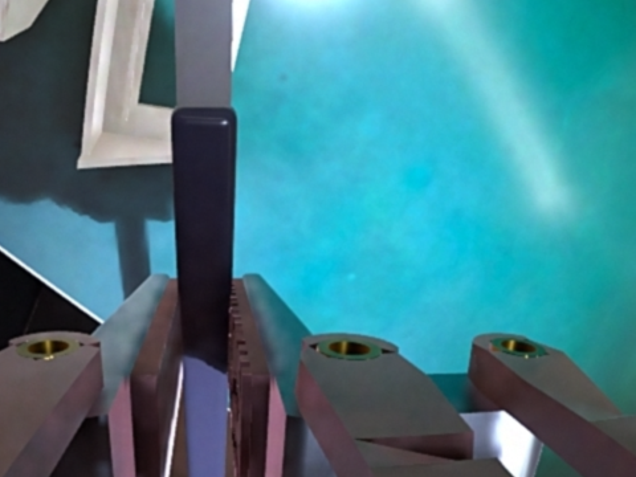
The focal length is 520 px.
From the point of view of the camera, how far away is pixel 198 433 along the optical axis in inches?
4.41

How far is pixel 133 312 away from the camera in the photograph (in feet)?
0.241

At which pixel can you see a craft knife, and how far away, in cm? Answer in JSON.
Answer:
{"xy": [204, 358], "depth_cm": 9.9}

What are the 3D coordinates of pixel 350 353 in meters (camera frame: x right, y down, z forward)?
(0.003, 0.011, 0.049)

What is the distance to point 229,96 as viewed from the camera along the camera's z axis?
7.5cm

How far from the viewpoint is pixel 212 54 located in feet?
0.232

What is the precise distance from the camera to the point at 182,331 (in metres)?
0.095

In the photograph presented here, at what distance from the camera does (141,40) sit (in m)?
0.167

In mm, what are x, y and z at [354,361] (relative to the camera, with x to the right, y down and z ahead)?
(3, 10, 44)

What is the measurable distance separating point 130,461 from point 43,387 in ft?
0.070

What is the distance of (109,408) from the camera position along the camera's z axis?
4.0cm

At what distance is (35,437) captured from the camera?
0.026m
